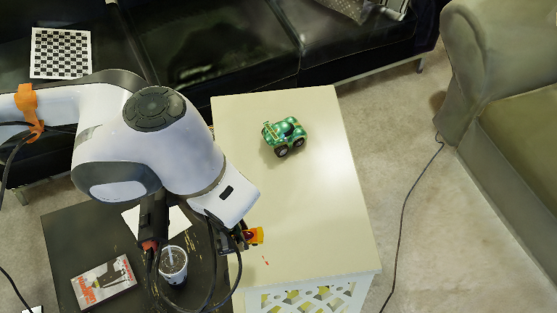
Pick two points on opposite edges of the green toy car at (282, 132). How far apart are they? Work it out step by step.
Real span ~ 7.4 cm
Endpoints: (267, 143), (298, 123)
Apparent span = sqrt((298 - 267)**2 + (143 - 123)**2) = 37 px
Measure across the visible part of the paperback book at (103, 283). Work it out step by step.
Real span ~ 17.2 cm
Endpoints: (76, 296), (131, 270)
Apparent span = sqrt((131 - 76)**2 + (296 - 270)**2) = 61 px
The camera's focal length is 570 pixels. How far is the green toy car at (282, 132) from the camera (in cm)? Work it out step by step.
Distance from the camera = focal length * real span / apparent span = 570 * 7.4 / 37 = 114.0 cm
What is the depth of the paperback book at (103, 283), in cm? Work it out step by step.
Distance from the camera = focal length * real span / apparent span = 570 * 17.2 / 61 = 160.7 cm
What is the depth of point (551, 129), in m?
2.067
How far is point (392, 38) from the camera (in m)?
2.440
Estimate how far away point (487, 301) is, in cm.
211.6
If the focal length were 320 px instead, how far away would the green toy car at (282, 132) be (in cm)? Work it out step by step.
Distance from the camera = focal length * real span / apparent span = 320 * 7.4 / 37 = 64.0 cm
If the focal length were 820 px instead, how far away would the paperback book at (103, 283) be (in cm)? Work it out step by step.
Distance from the camera = focal length * real span / apparent span = 820 * 17.2 / 61 = 231.2 cm
